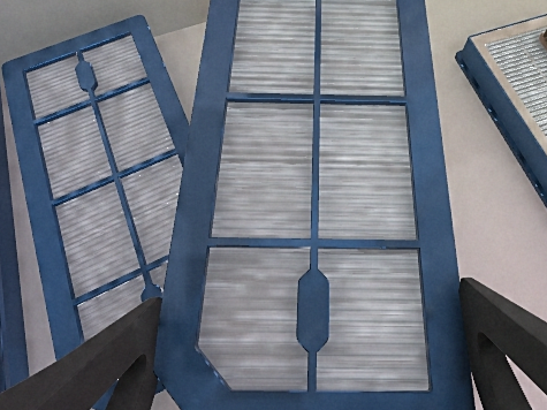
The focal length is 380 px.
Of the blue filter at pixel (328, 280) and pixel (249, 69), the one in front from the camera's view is the blue filter at pixel (328, 280).
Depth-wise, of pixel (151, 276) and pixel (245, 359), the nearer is pixel (245, 359).
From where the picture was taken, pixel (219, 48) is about 0.142 m away.
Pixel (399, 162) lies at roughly 0.125 m from the camera.
